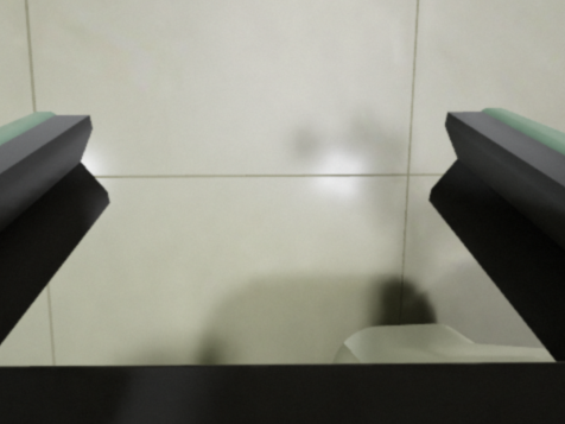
How far into the scene is the point at column 513, row 334, counting from the camera? A rough figure will do.
=> 82 centimeters
Give me the depth of the point at column 74, row 347. A rough figure will do.
=> 60 centimeters
need distance the point at column 459, row 277 to the point at column 74, row 347
A rough figure will do.
=> 70 centimeters
Which is nearer to us in this shot, the point at column 102, row 299 or the point at column 459, row 277?
=> the point at column 102, row 299
